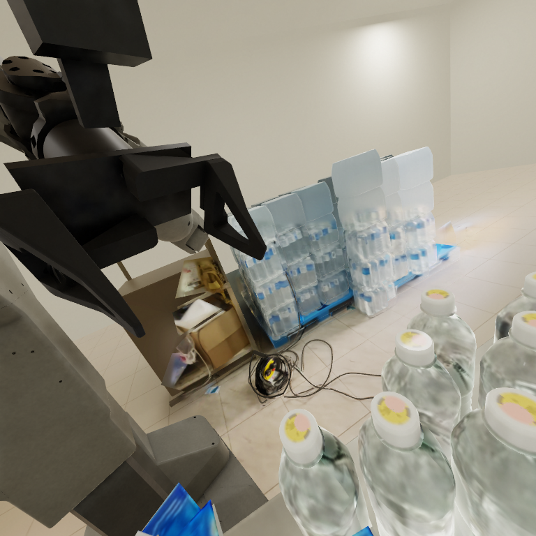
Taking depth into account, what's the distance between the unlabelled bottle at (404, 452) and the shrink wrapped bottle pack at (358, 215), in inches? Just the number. 58.5
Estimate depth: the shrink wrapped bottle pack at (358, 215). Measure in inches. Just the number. 56.5
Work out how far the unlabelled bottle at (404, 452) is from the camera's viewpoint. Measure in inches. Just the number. 5.2
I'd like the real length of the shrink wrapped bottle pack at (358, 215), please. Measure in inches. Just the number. 37.0
